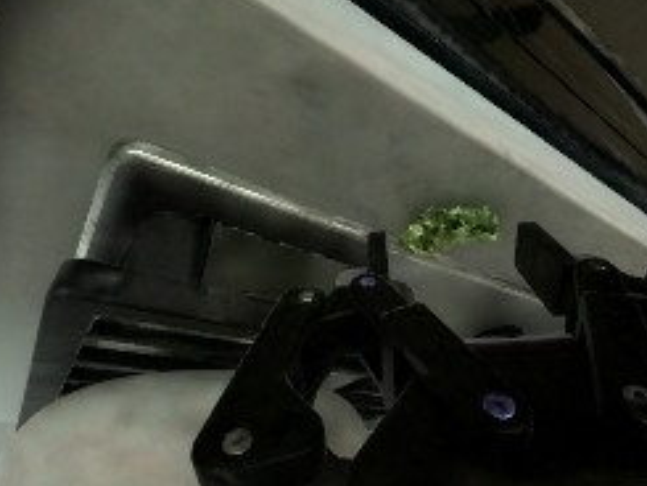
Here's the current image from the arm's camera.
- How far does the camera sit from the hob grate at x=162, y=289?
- 6.4 in
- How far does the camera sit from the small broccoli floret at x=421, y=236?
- 6.7 in
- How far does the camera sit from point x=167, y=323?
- 6.6 in
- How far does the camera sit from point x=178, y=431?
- 6.8 in
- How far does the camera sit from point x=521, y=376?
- 3.3 in
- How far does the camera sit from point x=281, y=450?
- 3.0 in
